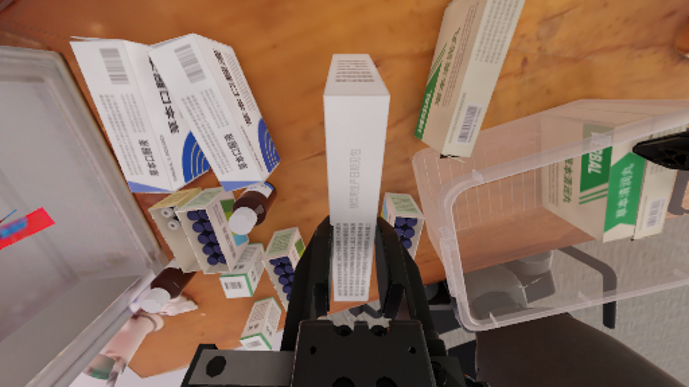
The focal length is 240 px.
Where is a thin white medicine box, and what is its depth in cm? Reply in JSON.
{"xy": [354, 233], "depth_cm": 13.7}
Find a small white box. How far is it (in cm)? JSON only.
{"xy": [233, 282], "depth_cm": 34.0}
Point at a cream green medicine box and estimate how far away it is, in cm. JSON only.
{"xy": [494, 22], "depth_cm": 20.3}
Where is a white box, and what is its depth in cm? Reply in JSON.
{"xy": [210, 75], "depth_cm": 22.9}
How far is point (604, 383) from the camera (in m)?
0.25
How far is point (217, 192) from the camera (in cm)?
34.3
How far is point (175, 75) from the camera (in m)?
0.23
